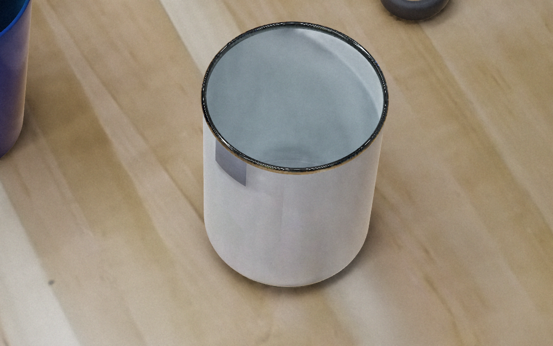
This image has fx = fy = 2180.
* **the point at <310, 326> depth:** 919 mm
* **the point at <431, 31> z distance from camera:** 1013 mm
* **estimated depth of the point at <481, 10>:** 1022 mm
* **the point at <431, 31>–the point at <1, 147> distance:** 208 mm
* **depth to the point at <432, 22>:** 1016 mm
* **straight-line distance the point at <430, 102> to the point at <152, 175>:** 132 mm
* **the point at <1, 147> observed depth:** 954 mm
